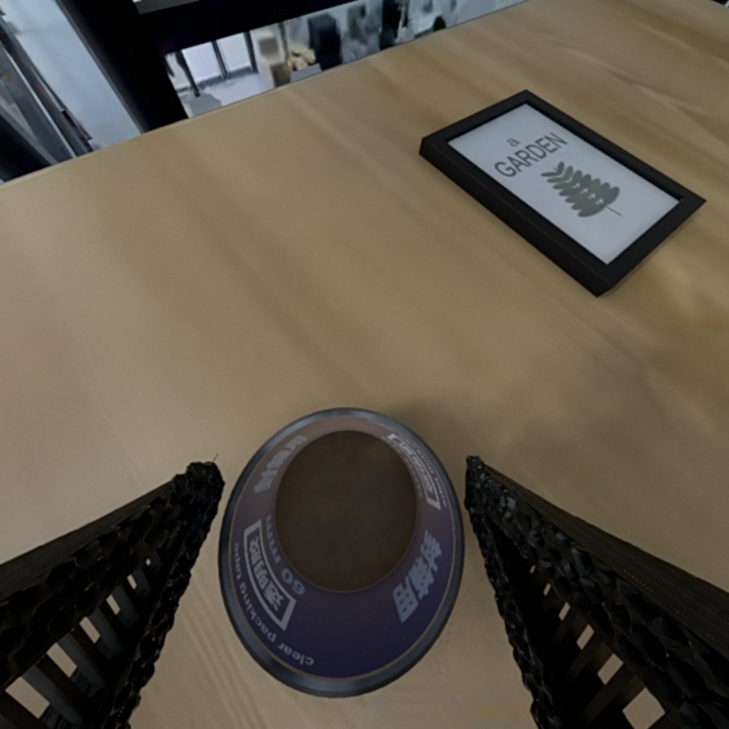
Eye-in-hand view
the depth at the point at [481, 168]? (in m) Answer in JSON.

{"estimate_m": 0.225}

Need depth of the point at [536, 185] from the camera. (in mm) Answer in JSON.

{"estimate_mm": 220}

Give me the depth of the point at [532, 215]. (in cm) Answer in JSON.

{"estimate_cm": 20.1}

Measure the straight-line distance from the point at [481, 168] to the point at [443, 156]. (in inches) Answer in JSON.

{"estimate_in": 1.4}

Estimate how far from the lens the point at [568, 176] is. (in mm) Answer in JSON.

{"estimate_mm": 227}

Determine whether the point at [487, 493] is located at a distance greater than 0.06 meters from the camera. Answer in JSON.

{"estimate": true}

